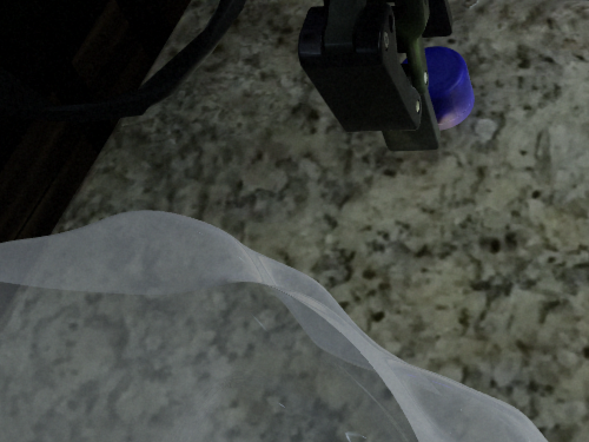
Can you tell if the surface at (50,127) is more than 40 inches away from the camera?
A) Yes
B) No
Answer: A
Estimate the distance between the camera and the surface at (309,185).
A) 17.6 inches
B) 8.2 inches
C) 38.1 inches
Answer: A
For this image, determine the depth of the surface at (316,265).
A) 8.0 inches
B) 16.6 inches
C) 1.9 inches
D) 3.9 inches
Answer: B
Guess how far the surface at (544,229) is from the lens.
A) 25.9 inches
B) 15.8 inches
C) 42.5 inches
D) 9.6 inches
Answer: B
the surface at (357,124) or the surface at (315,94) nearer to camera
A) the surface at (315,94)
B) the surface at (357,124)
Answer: B
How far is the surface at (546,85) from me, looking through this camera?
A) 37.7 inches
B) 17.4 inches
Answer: B
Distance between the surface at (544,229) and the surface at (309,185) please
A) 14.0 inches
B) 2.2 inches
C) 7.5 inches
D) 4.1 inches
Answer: D
